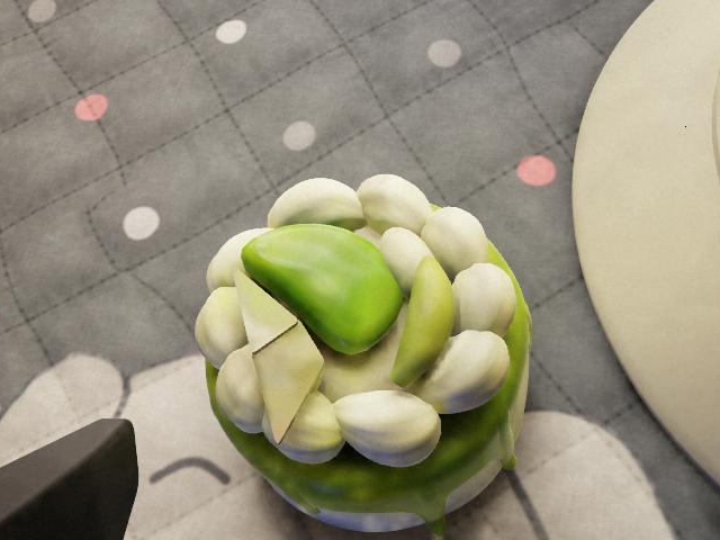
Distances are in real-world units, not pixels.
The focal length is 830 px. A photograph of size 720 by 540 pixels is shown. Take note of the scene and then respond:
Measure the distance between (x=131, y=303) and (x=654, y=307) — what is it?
12.7 cm

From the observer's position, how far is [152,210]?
225 millimetres

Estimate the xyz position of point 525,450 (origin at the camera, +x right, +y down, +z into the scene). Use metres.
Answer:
(0.037, 0.040, 0.184)

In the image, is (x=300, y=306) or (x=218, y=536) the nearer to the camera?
(x=300, y=306)

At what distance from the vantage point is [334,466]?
148mm

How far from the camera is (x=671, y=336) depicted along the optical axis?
0.18 m

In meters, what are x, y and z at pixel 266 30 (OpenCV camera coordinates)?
(-0.028, -0.071, 0.248)

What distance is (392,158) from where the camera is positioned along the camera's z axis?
222 mm

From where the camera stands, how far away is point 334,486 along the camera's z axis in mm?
148

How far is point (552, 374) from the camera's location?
0.19 metres

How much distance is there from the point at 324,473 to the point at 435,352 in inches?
1.19

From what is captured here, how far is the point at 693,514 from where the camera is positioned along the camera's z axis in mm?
173

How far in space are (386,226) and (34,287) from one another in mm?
110

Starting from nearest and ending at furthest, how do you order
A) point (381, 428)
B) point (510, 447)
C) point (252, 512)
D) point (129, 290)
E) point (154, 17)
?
1. point (381, 428)
2. point (510, 447)
3. point (252, 512)
4. point (129, 290)
5. point (154, 17)

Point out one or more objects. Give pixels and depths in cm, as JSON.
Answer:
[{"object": "green cake", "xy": [349, 419], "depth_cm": 14.1}]

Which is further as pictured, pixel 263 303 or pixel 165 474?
pixel 165 474

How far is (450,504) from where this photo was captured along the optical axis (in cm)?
16.9

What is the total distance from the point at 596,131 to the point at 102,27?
0.15 m
